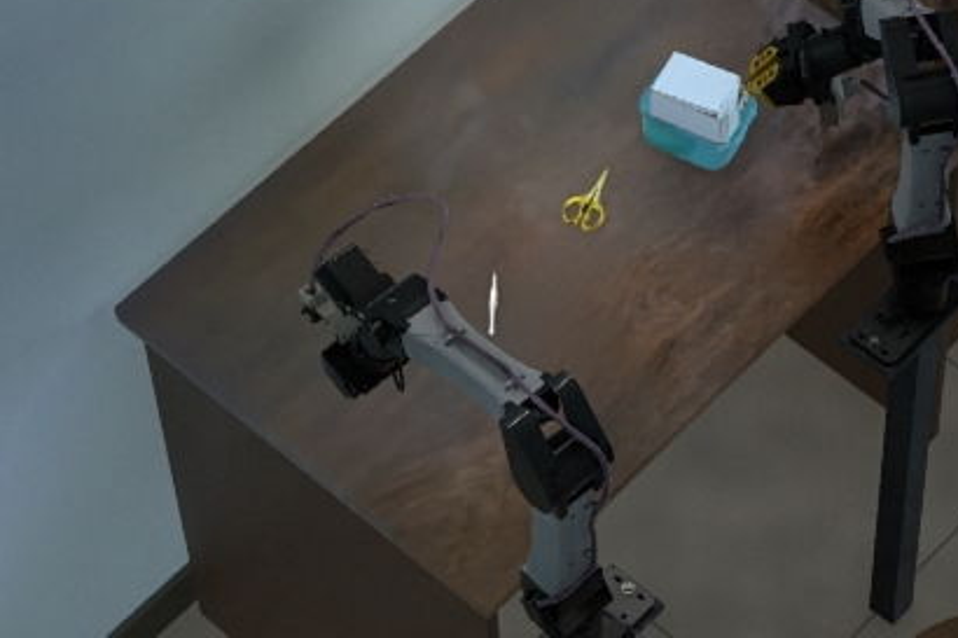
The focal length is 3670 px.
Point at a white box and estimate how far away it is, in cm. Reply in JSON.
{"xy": [699, 94], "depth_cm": 450.1}
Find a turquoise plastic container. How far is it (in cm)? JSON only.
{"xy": [657, 134], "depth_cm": 455.1}
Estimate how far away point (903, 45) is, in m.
4.133
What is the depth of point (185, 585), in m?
4.965
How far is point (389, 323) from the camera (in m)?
3.900
